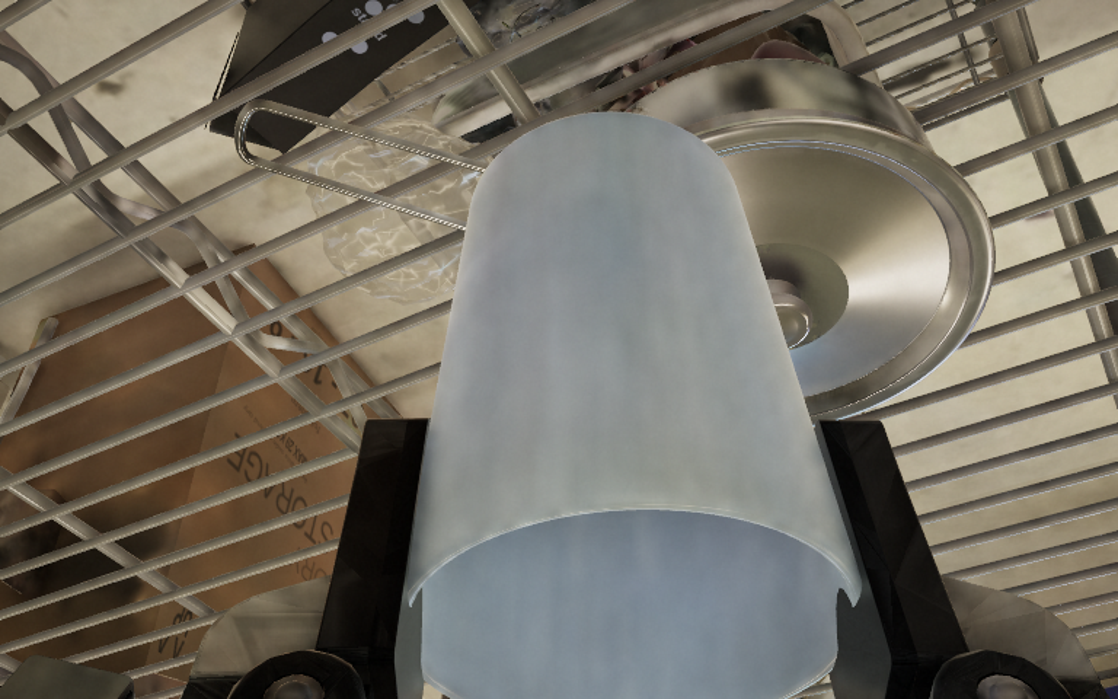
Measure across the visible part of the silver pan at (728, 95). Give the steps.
Physical size ≈ 5.5 cm
Edge pixels: (655, 89), (906, 109)
Size in the image = √((906 - 655)² + (109 - 89)²) = 252 px
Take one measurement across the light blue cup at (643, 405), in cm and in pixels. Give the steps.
Physical size ≈ 4.1 cm
Edge pixels: (433, 405), (806, 405)
Size in the image = 806 - 433 = 373 px
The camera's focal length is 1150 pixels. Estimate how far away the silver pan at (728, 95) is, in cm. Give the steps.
Depth = focal length · physical size / size in the image = 1150 · 5.5 / 252 = 25.1 cm
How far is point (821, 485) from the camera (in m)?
0.117
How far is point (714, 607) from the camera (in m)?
0.144
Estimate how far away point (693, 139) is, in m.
0.152
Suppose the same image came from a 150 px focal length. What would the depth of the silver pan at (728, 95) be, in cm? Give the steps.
Depth = focal length · physical size / size in the image = 150 · 5.5 / 252 = 3.3 cm
